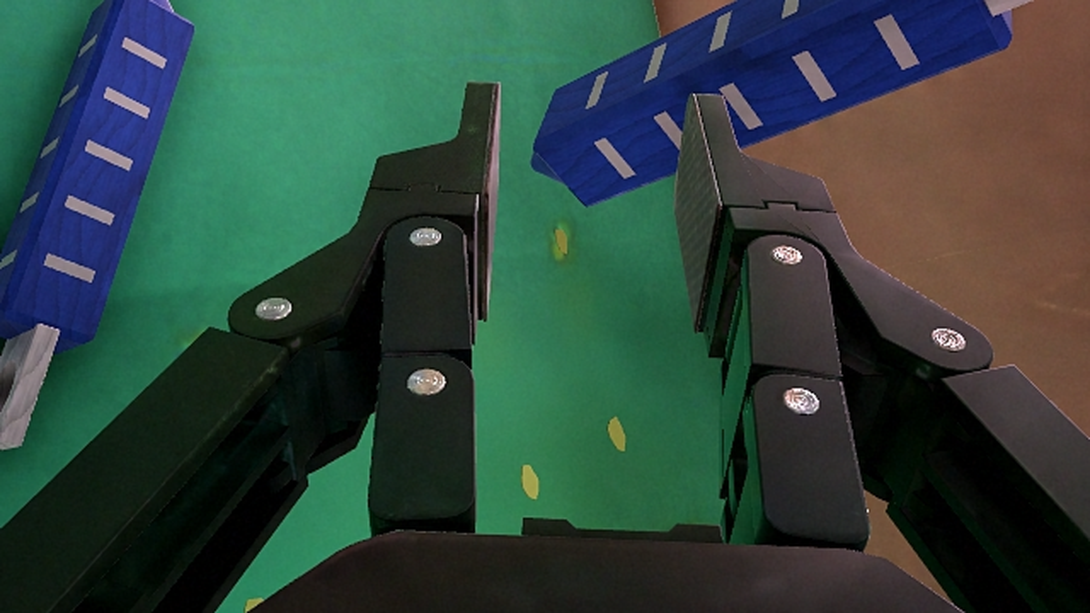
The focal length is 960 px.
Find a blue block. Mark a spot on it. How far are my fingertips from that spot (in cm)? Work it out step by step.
Where the fingertips would meet: at (590, 139), depth: about 16.6 cm
Blue block: at (67, 176), depth: about 22.5 cm
Forward = object depth - fingertip depth = 22.5 - 16.6 = 5.9 cm
Right of the fingertips: about -11.9 cm
Down from the fingertips: about -0.2 cm
Straight-line distance = sqrt(forward^2 + right^2 + down^2) = sqrt(5.9^2 + (-11.9)^2 + (-0.2)^2) = 13.3 cm
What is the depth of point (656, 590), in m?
0.078
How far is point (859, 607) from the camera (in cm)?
7.7
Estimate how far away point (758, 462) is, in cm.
9.3
